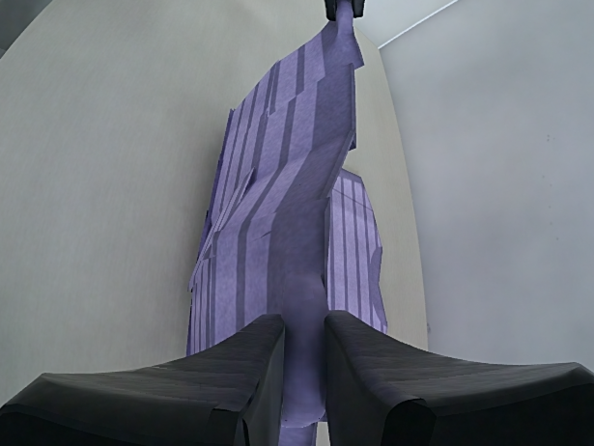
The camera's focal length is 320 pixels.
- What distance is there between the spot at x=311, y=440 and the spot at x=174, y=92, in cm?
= 33.8
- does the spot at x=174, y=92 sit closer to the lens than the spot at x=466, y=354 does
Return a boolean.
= True
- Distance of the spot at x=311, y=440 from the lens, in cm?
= 8.4
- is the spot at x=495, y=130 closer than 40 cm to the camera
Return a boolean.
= False
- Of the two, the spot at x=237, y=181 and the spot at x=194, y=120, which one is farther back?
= spot at x=194, y=120
